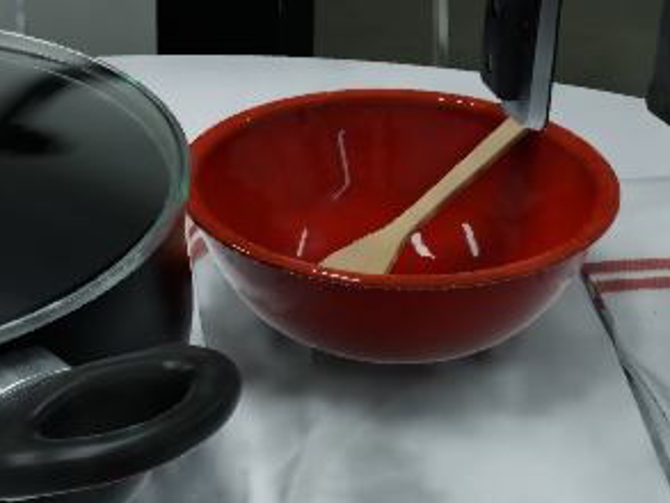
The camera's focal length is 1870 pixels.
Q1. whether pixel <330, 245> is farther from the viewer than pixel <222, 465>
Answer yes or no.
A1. yes

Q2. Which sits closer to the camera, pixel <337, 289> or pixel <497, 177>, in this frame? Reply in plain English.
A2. Closer: pixel <337, 289>

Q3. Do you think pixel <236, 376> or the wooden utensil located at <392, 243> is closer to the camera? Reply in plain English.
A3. It's pixel <236, 376>.

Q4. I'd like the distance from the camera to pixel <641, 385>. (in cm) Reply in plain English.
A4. Roughly 66.8 centimetres from the viewpoint.

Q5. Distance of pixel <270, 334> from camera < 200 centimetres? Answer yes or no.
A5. yes

